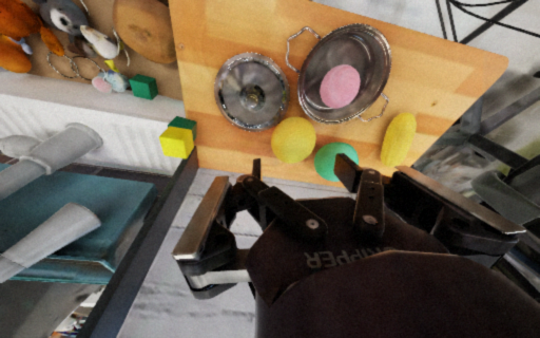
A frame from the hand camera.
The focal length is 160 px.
What's the depth of the silver pot lid seen at column 243, row 80 in this frame, in mm?
Approximately 206 millimetres.

Can you tell me whether the pink round toy seen at column 333, row 90 or the orange brown plush toy seen at column 21, row 21 is closer to the camera?
The nearer one is the pink round toy.

From where this photo was taken, how far away is the grey plush toy seen at column 70, row 22, in mm?
It's roughly 214 millimetres from the lens.

Which is farther out, the point at column 238, row 87 or the point at column 145, row 248?
It would be the point at column 238, row 87.

Tell me the distance between the camera and the yellow ball shaped fruit seen at column 301, row 142. Use mm.
202 millimetres.

